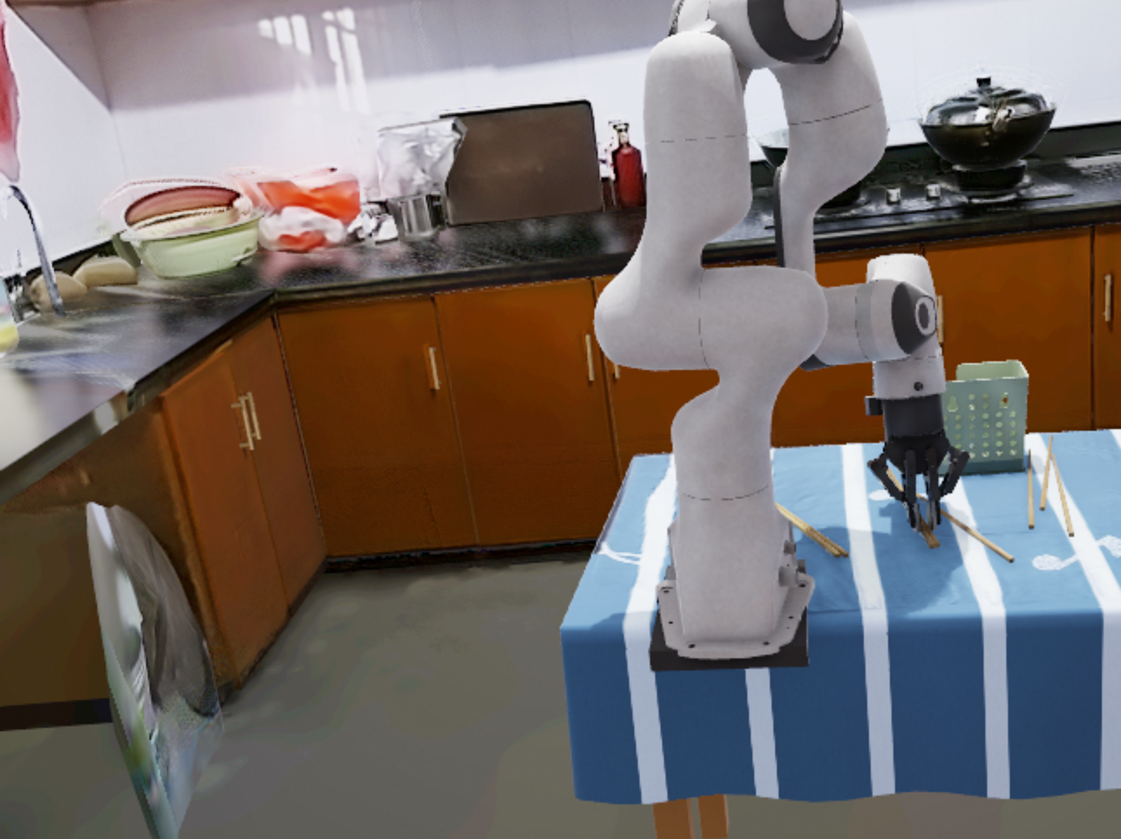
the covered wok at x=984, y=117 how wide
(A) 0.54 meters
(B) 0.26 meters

(B) 0.26 meters

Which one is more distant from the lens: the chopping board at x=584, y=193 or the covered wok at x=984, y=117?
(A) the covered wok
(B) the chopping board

(B) the chopping board

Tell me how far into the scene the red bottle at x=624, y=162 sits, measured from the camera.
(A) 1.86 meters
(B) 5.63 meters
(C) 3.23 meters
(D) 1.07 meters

(C) 3.23 meters

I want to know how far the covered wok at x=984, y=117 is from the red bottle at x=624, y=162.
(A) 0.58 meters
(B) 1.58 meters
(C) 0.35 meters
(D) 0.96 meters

(D) 0.96 meters

